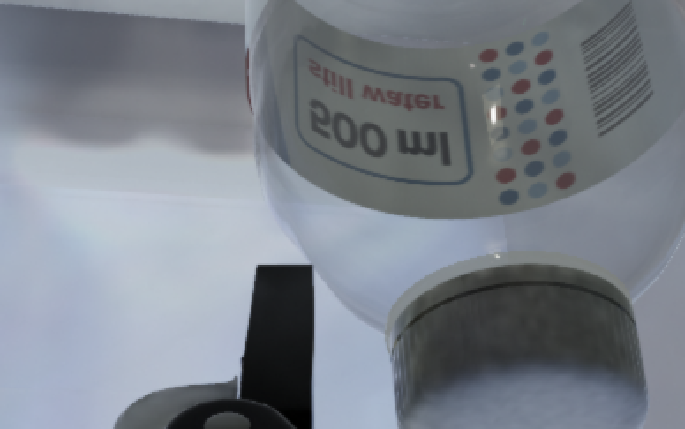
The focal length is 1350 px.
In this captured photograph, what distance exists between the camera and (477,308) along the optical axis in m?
0.149

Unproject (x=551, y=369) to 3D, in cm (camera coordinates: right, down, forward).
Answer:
(2.3, 1.7, 14.5)

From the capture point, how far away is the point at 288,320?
0.474 ft

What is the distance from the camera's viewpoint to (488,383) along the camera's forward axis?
0.481ft

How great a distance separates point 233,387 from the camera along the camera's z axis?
0.136 m

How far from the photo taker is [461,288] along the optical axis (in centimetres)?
15.2

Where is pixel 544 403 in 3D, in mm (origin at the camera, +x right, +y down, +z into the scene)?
(23, 21, 150)

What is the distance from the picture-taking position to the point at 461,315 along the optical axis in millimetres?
150

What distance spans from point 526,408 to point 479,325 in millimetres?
12

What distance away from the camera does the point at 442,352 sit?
0.149m

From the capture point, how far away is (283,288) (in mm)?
153

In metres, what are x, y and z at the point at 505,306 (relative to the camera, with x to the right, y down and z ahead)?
(0.018, 0.010, 0.148)

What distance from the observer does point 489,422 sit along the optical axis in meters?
0.153

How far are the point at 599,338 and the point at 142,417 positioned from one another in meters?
0.051
